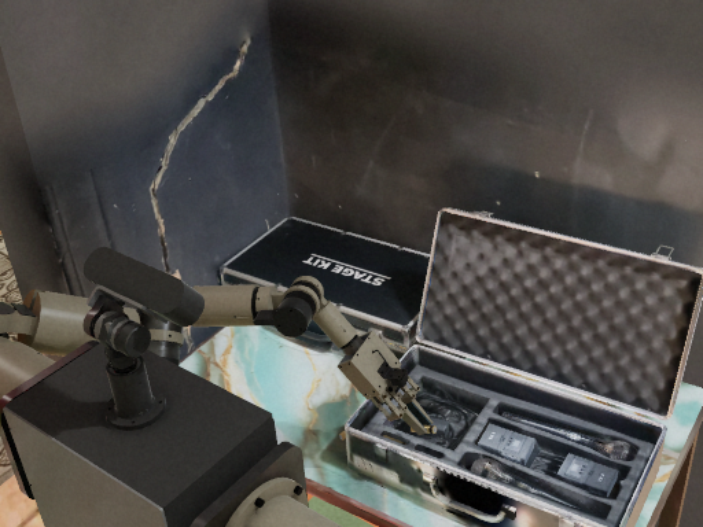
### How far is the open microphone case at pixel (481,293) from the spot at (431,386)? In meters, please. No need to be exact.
0.2

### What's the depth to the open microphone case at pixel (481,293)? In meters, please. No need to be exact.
1.7

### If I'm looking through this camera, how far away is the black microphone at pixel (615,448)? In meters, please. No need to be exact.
1.6

